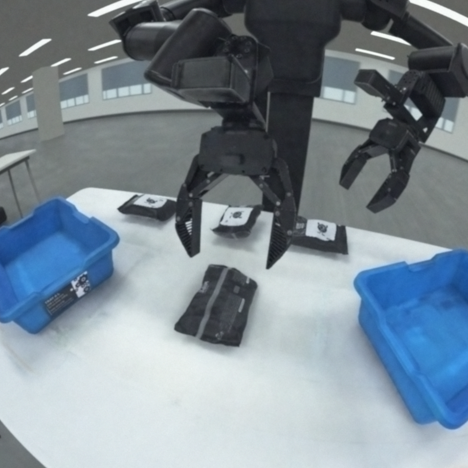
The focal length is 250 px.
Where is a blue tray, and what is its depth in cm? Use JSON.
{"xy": [454, 322], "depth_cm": 32.6}
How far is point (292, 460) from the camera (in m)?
0.185
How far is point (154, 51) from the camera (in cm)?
26.0
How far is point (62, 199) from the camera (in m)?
0.446
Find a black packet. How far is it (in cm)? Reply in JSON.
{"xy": [223, 319], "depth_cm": 30.5}
